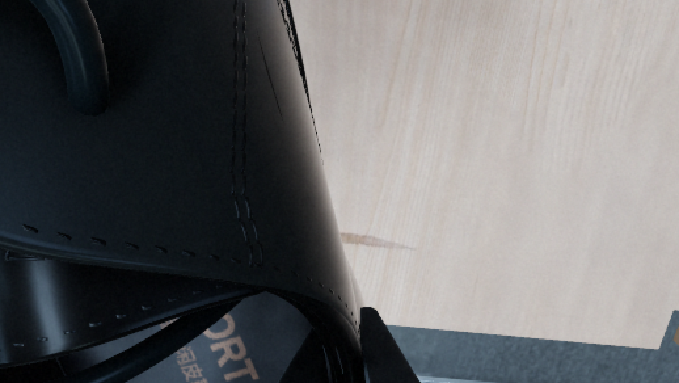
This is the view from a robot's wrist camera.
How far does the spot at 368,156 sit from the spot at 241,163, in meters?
0.322 m
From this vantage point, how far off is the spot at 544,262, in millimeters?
409 mm
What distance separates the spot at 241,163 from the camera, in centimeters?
6.2 cm
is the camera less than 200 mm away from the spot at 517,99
No
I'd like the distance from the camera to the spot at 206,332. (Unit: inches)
5.2 in
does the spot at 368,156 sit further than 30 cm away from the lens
Yes
